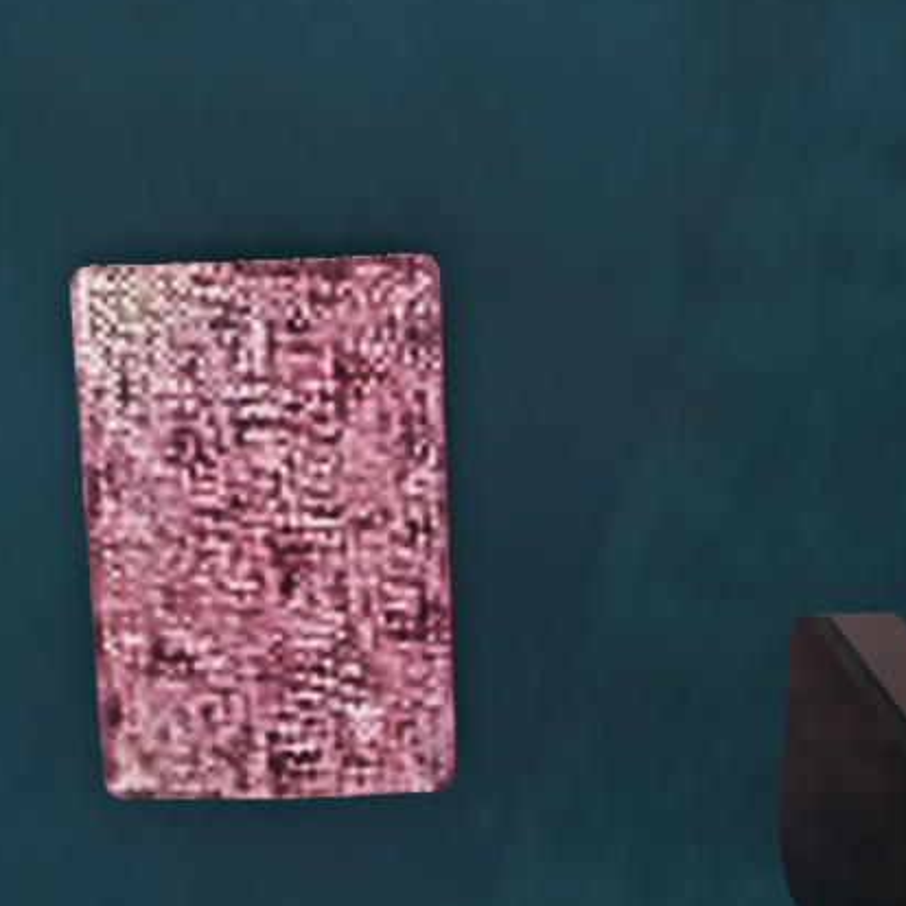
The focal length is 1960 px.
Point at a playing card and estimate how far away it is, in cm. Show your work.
Location: (300, 664)
Endpoints: (254, 262), (275, 798)
Apparent size = sqrt((275 - 254)**2 + (798 - 262)**2) = 536 px
Actual size ~ 8.7 cm
Distance from the camera = focal length * actual size / apparent size = 1960 * 8.7 / 536 = 31.8 cm
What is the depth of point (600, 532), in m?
0.308
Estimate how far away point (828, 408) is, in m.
0.303
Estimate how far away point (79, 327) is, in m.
0.303
